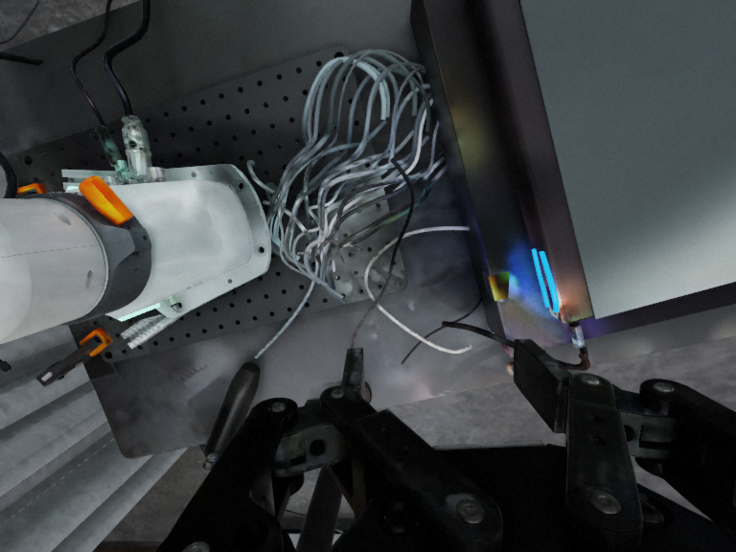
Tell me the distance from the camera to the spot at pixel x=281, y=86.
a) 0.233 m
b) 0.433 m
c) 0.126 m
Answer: b
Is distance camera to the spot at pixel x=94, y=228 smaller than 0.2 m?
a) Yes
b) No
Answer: b
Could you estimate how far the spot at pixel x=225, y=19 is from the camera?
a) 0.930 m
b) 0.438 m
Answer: b
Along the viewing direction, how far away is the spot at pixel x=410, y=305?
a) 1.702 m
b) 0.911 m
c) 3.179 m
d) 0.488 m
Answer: d
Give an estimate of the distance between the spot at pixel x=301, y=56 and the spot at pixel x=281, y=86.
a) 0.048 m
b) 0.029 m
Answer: a
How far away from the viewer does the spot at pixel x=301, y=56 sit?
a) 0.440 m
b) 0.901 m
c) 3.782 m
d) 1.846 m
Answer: a
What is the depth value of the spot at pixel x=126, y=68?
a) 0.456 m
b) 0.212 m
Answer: a
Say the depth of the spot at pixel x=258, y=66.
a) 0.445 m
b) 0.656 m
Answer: a
